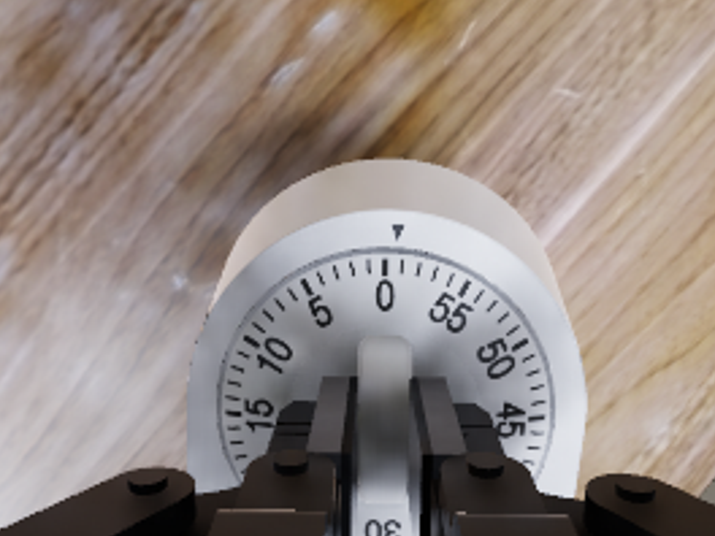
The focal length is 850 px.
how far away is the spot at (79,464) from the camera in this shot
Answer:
0.241 metres
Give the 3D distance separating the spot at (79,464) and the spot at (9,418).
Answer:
0.024 metres
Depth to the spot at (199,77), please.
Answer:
0.234 metres
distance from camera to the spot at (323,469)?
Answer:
0.114 metres
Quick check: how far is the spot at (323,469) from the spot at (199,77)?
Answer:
0.149 metres
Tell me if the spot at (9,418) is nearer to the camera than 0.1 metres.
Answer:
No
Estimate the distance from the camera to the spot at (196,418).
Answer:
0.165 metres
